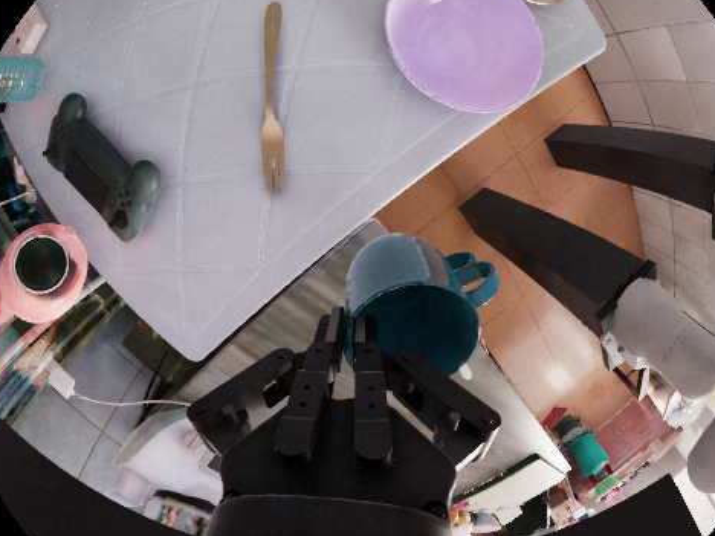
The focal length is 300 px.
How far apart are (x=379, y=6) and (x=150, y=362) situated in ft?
2.95

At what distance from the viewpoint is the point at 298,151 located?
0.29 meters

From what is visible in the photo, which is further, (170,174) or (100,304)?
(100,304)

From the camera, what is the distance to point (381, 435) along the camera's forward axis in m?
0.09

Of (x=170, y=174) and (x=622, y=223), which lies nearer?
(x=170, y=174)

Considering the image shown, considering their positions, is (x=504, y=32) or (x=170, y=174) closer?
(x=504, y=32)

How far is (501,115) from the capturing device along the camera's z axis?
274 millimetres

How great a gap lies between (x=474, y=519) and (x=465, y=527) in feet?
0.31

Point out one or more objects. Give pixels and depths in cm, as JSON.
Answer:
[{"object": "metal fork", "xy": [269, 145], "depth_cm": 28.1}, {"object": "black game controller", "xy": [86, 156], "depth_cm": 23.4}, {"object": "purple bowl", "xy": [457, 63], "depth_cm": 24.5}, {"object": "white rectangular slab", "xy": [532, 480], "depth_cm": 63.2}]

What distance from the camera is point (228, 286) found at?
348 millimetres

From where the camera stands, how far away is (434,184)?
1053mm

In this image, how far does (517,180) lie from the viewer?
3.462 feet

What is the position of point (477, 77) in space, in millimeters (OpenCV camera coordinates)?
(123, -201, 248)

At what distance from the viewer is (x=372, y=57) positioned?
0.25m

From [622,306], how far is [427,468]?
532 millimetres

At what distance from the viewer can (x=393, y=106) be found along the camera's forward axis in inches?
10.68

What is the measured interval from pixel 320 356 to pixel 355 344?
0.067 feet

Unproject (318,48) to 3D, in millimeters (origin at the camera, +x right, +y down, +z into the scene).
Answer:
(-41, -222, 241)
